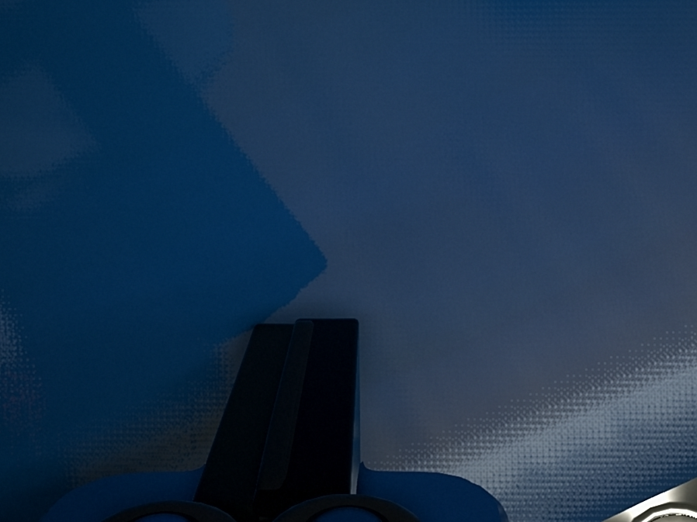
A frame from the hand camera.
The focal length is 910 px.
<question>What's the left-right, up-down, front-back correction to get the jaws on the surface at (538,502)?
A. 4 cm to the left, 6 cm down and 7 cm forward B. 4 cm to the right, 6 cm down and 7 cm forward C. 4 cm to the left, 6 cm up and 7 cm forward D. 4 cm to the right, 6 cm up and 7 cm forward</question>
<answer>B. 4 cm to the right, 6 cm down and 7 cm forward</answer>
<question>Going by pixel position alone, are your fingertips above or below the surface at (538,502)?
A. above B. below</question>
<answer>A. above</answer>
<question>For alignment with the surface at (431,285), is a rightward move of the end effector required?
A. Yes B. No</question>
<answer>A. Yes</answer>
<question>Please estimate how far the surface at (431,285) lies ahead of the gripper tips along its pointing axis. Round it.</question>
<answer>1 cm</answer>
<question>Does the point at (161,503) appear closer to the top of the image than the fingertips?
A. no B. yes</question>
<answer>A. no</answer>
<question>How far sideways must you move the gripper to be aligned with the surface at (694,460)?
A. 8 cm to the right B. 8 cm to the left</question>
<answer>A. 8 cm to the right</answer>
